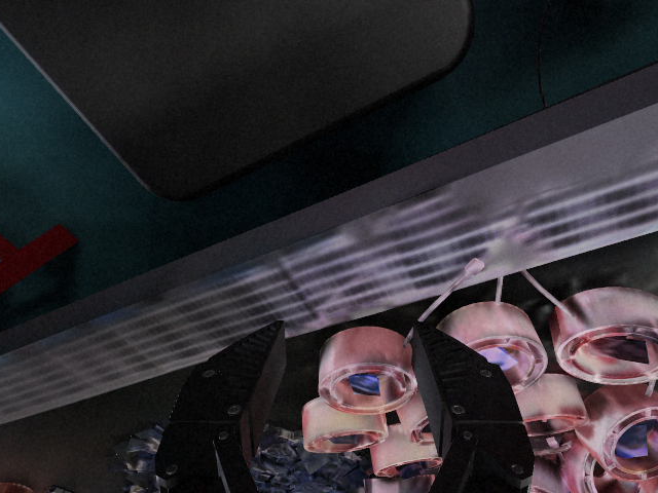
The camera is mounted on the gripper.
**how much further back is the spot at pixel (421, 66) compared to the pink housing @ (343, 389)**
27.7 centimetres

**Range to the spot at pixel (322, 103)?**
53.2 centimetres

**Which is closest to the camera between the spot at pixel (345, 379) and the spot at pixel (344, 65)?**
The spot at pixel (345, 379)

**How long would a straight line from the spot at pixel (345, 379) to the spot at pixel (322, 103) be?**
42.6 centimetres

